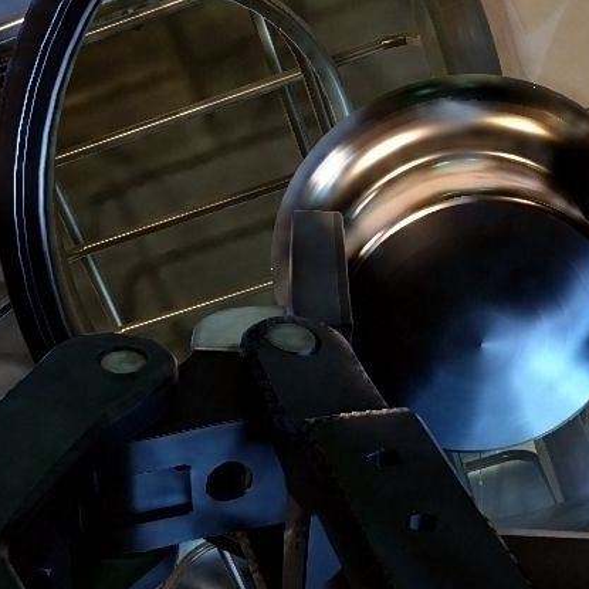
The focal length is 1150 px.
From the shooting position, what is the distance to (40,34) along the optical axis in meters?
0.179

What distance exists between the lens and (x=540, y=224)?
156 millimetres

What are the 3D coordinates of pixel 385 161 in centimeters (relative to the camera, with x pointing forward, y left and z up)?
(17.0, -1.3, 1.9)

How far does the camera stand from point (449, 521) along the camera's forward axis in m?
0.091

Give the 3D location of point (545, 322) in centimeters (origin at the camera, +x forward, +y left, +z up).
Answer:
(15.9, -3.5, -0.4)

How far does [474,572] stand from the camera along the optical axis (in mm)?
86

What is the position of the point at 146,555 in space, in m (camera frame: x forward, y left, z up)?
(0.128, 0.017, -0.029)

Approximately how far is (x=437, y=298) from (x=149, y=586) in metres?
0.057

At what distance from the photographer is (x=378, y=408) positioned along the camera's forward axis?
0.115m

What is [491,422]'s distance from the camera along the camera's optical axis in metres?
0.168

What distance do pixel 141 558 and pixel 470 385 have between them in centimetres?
5.8

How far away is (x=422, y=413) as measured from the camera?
0.167 m

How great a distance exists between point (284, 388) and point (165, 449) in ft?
0.048

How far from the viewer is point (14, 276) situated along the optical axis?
0.197 meters

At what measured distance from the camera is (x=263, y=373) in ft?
0.395
